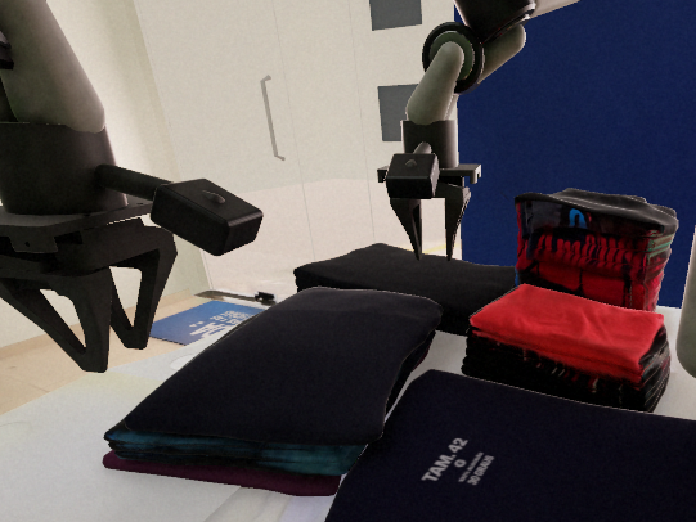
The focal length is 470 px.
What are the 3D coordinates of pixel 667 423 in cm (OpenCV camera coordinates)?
(24.7, 12.6, 30.5)

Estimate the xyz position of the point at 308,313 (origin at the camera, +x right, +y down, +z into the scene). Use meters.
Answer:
(-0.035, 0.063, 0.546)

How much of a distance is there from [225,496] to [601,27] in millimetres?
1941

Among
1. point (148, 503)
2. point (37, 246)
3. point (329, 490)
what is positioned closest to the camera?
point (37, 246)

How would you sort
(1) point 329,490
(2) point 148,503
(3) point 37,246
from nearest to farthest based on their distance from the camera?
(3) point 37,246
(1) point 329,490
(2) point 148,503

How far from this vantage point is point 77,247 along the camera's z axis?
30.6 cm

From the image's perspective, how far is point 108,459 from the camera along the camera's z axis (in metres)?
0.416

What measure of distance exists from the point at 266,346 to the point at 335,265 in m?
0.311

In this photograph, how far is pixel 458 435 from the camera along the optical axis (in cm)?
33.8

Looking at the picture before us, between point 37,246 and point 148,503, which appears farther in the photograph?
point 148,503

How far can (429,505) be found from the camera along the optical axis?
273mm

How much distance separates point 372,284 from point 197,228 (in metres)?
0.406

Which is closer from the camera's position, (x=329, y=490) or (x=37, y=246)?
(x=37, y=246)

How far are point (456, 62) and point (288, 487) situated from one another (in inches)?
15.22

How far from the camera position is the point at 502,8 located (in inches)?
17.10

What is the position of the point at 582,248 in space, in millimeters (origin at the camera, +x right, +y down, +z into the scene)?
(261, -14, 487)

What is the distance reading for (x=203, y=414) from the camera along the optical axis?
37.2cm

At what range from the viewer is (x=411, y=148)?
0.503m

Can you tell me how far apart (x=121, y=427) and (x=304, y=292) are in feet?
0.919

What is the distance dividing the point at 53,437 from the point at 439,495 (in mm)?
366

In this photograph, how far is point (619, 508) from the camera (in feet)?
0.777

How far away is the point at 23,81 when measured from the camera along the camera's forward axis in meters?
0.293
